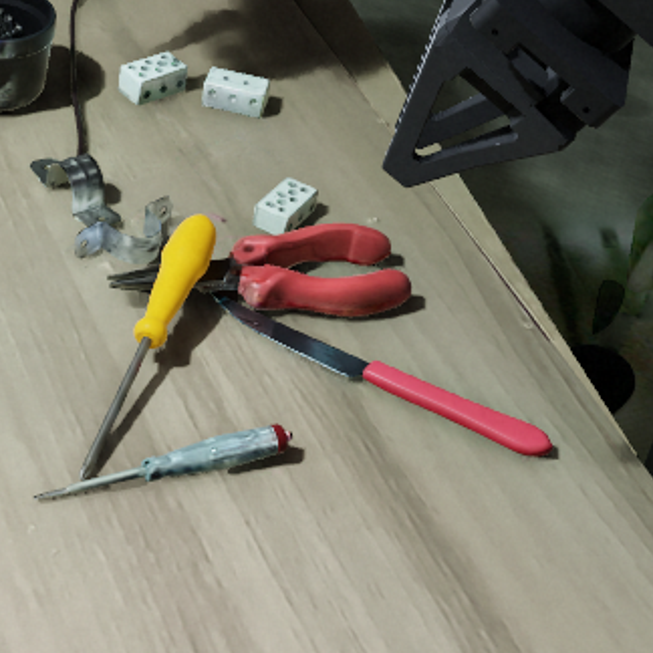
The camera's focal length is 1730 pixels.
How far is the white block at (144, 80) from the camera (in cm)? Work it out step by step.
Actual span ≈ 4.4 cm
Edges: (119, 89), (187, 66)
Apparent span = √((187 - 119)² + (89 - 66)²) = 72 px
Depth = focal length × actual span / apparent span = 1730 × 4.4 / 72 = 105.7 cm
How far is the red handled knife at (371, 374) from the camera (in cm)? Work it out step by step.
Actual span ≈ 17.6 cm
Edges: (233, 317), (551, 449)
Apparent span = √((551 - 233)² + (449 - 317)²) = 344 px
Depth = focal length × actual span / apparent span = 1730 × 17.6 / 344 = 88.5 cm
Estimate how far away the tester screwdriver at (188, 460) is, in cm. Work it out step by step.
Actual span ≈ 12.5 cm
Edges: (34, 499), (292, 434)
Apparent span = √((292 - 34)² + (499 - 434)²) = 266 px
Depth = focal length × actual span / apparent span = 1730 × 12.5 / 266 = 81.3 cm
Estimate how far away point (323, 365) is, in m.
0.88
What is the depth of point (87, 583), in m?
0.74
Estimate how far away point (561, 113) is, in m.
0.66
